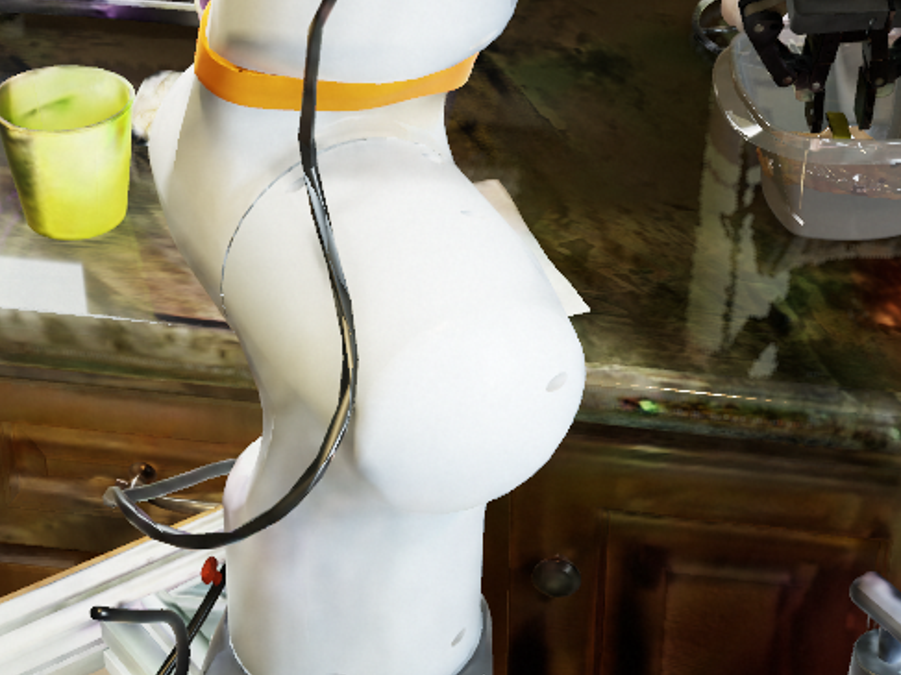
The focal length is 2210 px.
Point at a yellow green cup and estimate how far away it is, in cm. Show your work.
Pixel: (63, 108)
Opposite edges: (61, 65), (61, 239)
Size in the image = 239 − 65 = 174 px
True size ≈ 10.7 cm
Depth = focal length × true size / size in the image = 2210 × 10.7 / 174 = 135.9 cm
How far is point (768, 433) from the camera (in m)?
1.260
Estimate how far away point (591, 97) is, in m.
1.520
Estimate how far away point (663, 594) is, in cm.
136.1
